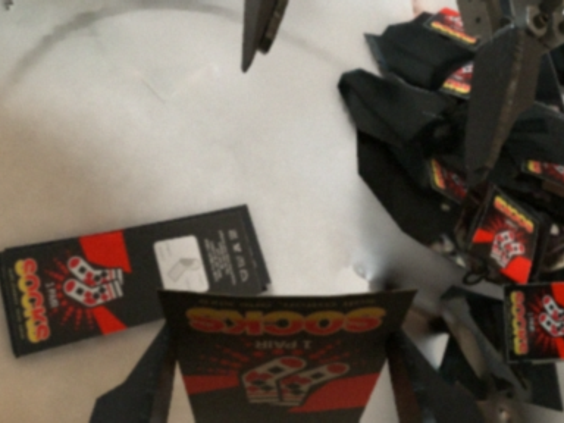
Q1. quick check: the surface at (400, 221) or the rectangular card at pixel (56, 291) closer to cam?
A1. rectangular card at pixel (56, 291)

Q2. How far from the camera would you say the surface at (272, 420) is, in inches? Digits only.
A2. 7.8

Q3. Less than 3in from the camera: is that where the surface at (340, 307) is? (yes/no)
A3. No

Q4. depth of the surface at (150, 348)
Give it in inches. Digits only.
A4. 5.4

